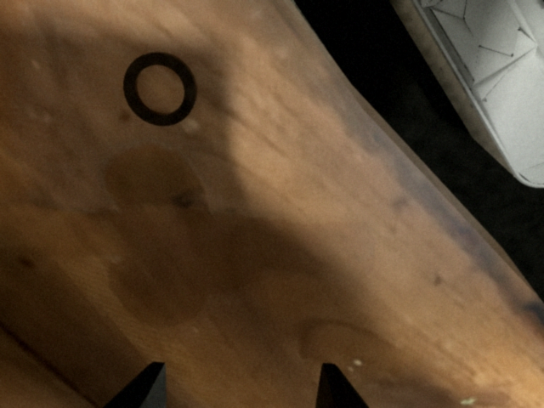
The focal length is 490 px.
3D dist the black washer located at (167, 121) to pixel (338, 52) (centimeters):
77
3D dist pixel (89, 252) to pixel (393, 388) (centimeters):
11
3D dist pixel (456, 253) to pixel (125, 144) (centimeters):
10
